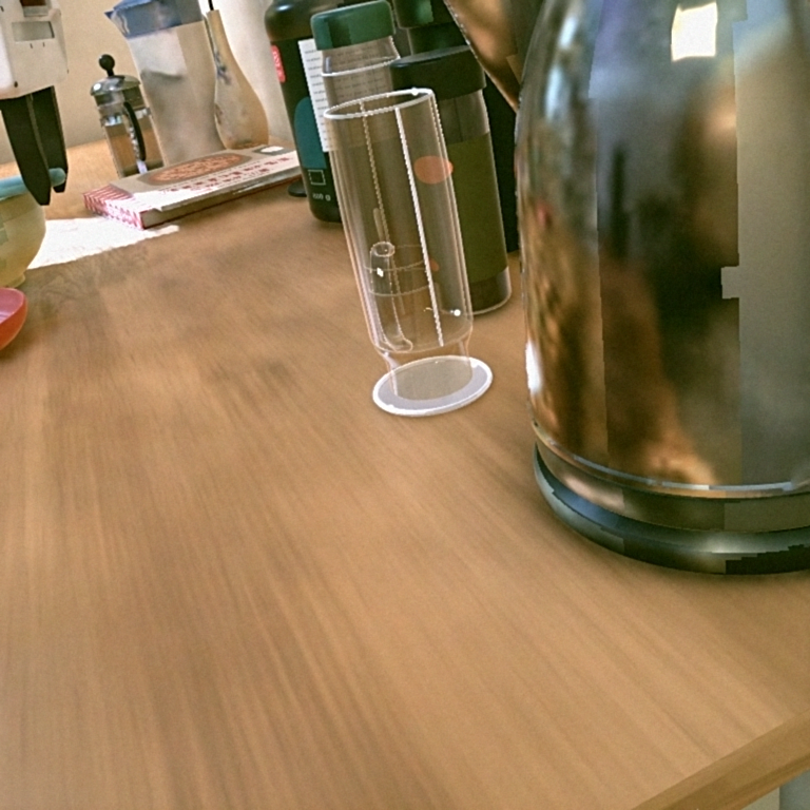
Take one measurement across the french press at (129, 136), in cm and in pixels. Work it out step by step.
Actual span ≈ 7.3 cm
Edges: (107, 143), (155, 128)
Span in pixels = √((155 − 107)² + (143 − 128)²) = 50 px
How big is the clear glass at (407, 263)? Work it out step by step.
Actual span ≈ 16.4 cm
Edges: (374, 96), (438, 413)
Span in pixels = √((438 − 374)² + (413 − 96)²) = 323 px
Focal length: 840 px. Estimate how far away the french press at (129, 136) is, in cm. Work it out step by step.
Depth = focal length × actual span ÷ span in pixels = 840 × 7.3 ÷ 50 = 122.6 cm
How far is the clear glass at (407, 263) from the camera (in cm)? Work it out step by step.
Depth = focal length × actual span ÷ span in pixels = 840 × 16.4 ÷ 323 = 42.7 cm
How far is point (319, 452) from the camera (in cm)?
42.5
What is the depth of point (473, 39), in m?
0.294
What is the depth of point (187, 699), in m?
0.289
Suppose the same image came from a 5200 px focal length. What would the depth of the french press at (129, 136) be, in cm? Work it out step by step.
Depth = focal length × actual span ÷ span in pixels = 5200 × 7.3 ÷ 50 = 759.2 cm
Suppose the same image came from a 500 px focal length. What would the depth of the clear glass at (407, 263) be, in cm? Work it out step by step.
Depth = focal length × actual span ÷ span in pixels = 500 × 16.4 ÷ 323 = 25.4 cm
